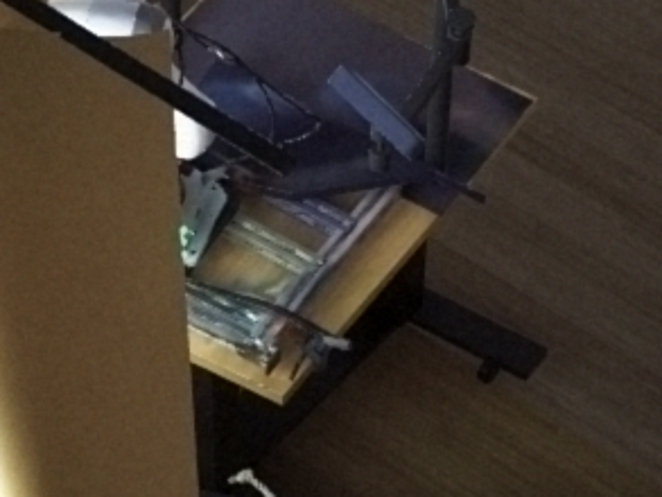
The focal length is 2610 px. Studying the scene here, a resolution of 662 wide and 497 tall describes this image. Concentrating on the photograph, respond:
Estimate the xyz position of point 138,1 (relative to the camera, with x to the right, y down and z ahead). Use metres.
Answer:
(-0.268, -0.345, 3.640)

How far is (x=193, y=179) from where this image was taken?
4.13 meters

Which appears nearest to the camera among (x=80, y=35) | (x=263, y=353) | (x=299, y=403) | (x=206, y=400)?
(x=80, y=35)

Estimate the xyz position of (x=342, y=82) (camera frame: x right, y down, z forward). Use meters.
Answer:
(0.016, -0.231, 3.632)

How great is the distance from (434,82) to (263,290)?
57.5 centimetres

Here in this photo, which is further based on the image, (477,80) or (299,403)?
(299,403)

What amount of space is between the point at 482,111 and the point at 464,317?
65.1 cm

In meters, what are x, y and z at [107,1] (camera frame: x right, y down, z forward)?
(-0.304, -0.336, 3.551)

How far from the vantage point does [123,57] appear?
2113 mm

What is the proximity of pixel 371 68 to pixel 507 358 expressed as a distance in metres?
0.72

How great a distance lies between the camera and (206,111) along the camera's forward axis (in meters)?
2.08

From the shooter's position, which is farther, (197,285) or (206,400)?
(206,400)

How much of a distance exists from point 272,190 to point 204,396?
1.378 ft

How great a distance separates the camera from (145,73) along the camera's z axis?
6.901 feet

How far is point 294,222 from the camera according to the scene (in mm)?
4263

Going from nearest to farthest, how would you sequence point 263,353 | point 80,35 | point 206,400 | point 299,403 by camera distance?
point 80,35
point 263,353
point 206,400
point 299,403

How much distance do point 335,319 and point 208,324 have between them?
206 mm

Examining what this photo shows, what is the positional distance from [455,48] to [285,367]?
2.002 feet

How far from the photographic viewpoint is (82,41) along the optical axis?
2.13 metres

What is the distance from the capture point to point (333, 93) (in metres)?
4.43

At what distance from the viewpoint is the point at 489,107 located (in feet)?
14.51

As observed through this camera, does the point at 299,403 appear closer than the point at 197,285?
No

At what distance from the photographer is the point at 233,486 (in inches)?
184.97
